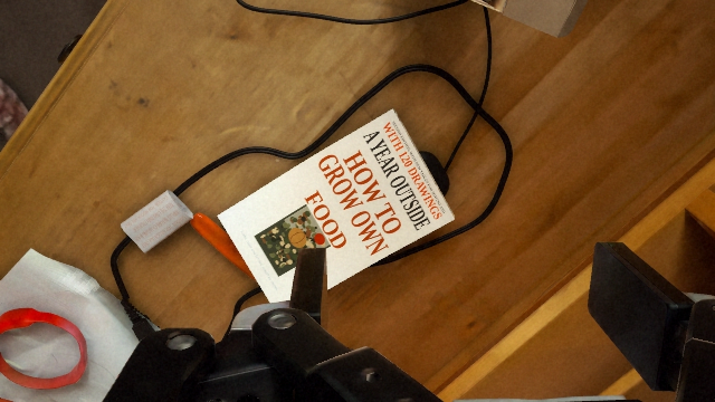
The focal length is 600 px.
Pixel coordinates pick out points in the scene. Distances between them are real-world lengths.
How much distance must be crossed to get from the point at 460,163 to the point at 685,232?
0.195 meters

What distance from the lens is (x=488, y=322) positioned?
0.619m

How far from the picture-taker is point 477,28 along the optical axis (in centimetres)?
48.7

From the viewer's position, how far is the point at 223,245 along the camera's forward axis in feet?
1.769

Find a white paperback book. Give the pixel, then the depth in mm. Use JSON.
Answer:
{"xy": [344, 201], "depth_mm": 508}

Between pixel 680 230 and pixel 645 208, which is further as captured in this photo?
pixel 645 208

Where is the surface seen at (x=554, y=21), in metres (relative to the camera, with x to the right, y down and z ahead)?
(0.105, -0.096, 0.321)

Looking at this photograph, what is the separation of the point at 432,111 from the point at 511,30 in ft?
0.295

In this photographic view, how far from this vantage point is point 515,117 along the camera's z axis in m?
0.523

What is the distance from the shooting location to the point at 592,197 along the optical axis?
1.852 feet

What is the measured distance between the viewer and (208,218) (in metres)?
0.531

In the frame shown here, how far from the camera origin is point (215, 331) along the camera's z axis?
0.596m

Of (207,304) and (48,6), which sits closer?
(207,304)

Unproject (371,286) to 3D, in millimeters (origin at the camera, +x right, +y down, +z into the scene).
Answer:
(14, 84, 588)

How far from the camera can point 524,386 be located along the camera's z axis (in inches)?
17.62

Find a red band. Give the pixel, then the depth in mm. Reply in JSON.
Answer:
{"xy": [12, 322], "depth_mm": 547}

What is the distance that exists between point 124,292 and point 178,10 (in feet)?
0.862

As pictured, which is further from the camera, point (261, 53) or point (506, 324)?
point (506, 324)

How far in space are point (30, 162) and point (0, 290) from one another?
131 millimetres
